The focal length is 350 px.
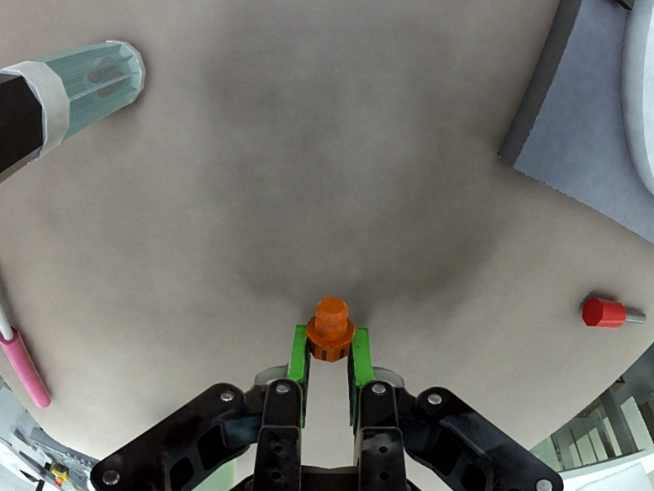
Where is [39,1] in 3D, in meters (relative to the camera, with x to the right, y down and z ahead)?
(-0.111, -0.097, 0.082)

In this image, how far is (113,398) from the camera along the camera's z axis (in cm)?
24.9

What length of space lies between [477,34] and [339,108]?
0.187 feet

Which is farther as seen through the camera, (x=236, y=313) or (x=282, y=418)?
(x=236, y=313)

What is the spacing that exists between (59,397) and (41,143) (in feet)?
1.117

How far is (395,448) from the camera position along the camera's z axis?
84 millimetres

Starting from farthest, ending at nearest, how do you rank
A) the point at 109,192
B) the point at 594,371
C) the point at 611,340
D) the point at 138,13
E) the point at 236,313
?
the point at 594,371
the point at 611,340
the point at 236,313
the point at 109,192
the point at 138,13

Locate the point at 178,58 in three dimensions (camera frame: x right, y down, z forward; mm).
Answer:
(-51, -65, 104)

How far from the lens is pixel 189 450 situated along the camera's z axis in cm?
8.9

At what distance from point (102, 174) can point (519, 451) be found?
0.184 metres

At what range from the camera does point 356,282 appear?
0.534 feet

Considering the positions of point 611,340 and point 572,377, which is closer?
point 611,340

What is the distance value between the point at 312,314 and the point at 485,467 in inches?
4.40

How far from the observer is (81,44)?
96mm

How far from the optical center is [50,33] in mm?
91

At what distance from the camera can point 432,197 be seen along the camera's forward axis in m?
0.137

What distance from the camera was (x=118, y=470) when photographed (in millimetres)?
71
